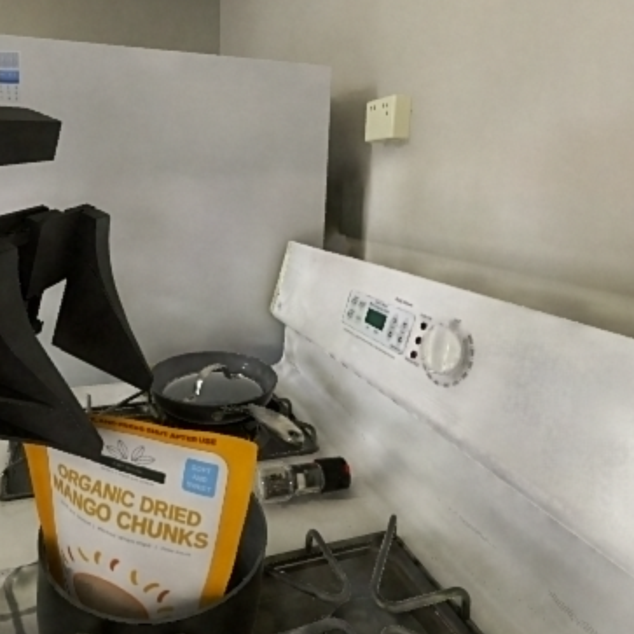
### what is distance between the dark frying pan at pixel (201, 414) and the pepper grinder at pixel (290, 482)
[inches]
~5.9 inches

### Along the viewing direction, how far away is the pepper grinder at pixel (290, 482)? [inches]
~23.5 inches

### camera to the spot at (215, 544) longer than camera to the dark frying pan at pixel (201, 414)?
no

